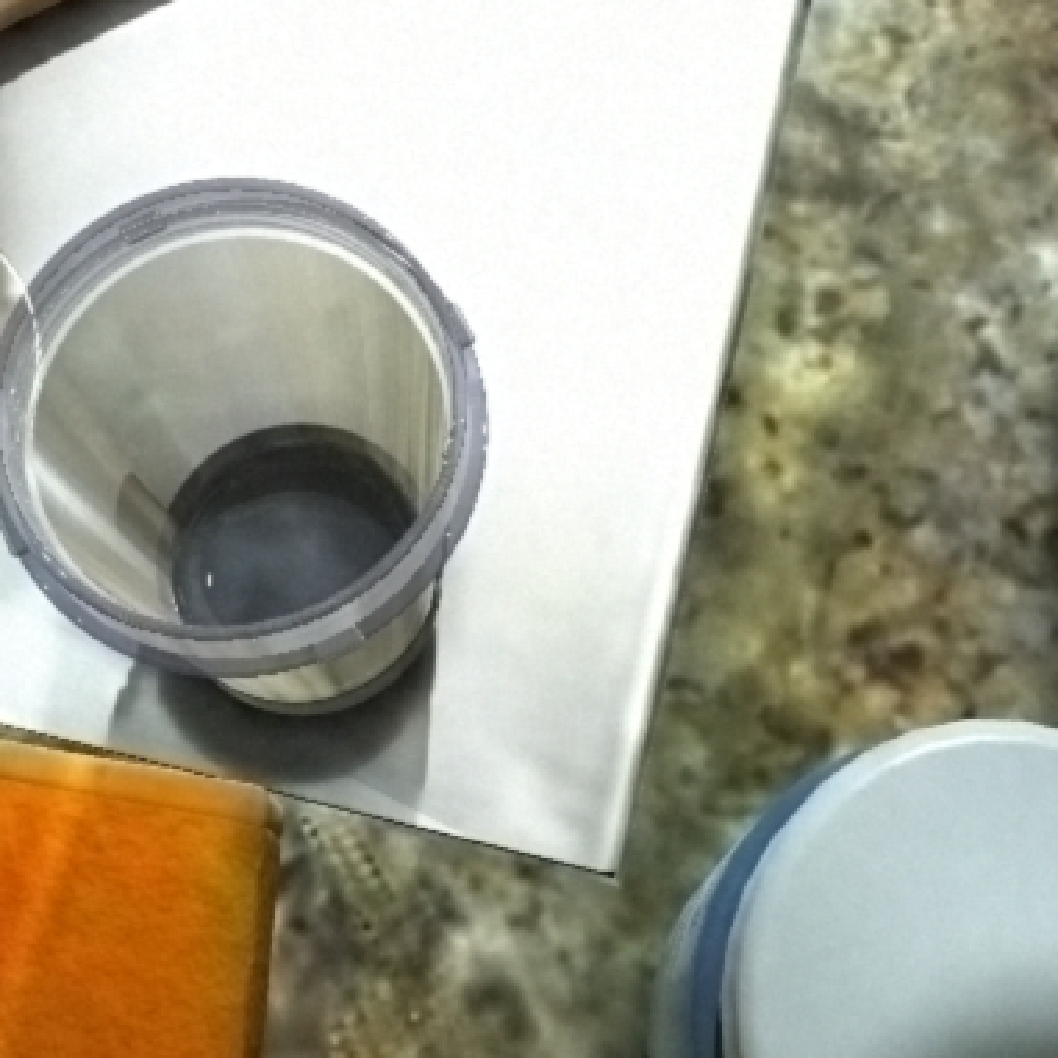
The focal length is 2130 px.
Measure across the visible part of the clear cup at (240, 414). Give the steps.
True size: about 10.3 cm
Opposite edges: (152, 666), (318, 192)
Apparent size = sqrt((318 - 152)^2 + (666 - 192)^2) = 502 px
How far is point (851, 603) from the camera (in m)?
0.404
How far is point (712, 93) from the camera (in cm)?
61.1
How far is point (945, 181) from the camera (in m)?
0.430
